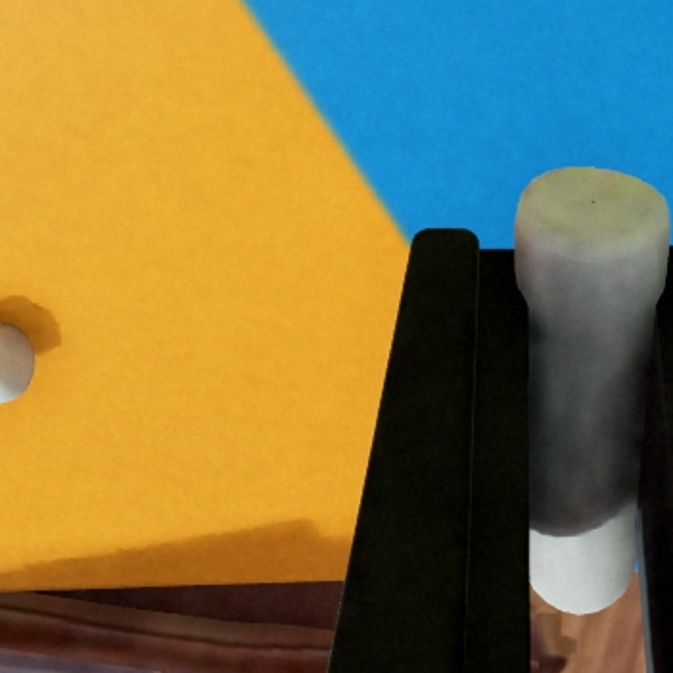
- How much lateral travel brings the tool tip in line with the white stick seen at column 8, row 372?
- 61 mm left
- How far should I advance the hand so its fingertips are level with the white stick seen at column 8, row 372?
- 41 mm
